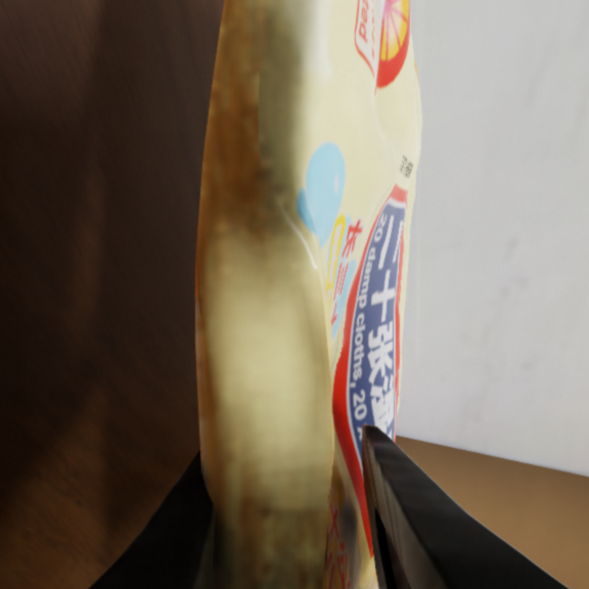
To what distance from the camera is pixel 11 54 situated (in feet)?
0.342

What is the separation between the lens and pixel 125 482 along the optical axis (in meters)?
0.167

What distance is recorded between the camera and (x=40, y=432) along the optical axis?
12.8 cm

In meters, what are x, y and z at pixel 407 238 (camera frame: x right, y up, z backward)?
(0.032, 0.016, -0.137)

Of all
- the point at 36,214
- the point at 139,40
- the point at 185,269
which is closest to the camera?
the point at 36,214

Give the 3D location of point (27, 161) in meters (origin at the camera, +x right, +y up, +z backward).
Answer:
(-0.065, 0.032, -0.112)

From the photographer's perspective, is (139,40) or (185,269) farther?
(185,269)

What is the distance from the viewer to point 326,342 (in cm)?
5.6

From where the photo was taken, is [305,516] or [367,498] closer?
[305,516]

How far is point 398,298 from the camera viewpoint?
132mm

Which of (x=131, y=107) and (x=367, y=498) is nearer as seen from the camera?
(x=367, y=498)

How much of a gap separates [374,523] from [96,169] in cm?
11.4

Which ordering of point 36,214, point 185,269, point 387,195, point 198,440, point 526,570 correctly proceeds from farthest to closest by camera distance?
point 198,440
point 185,269
point 36,214
point 387,195
point 526,570

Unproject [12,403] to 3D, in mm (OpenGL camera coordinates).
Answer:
(-70, -27, -119)

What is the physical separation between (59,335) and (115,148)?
2.23 inches

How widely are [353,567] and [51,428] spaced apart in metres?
0.088

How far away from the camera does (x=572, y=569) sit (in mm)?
436

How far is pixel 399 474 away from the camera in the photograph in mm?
71

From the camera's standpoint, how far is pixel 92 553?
0.156m

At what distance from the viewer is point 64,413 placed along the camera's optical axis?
13.6 centimetres

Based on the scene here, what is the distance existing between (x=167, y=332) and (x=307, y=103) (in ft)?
0.456

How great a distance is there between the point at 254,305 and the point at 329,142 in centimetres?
2.3

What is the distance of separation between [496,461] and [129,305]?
476 mm
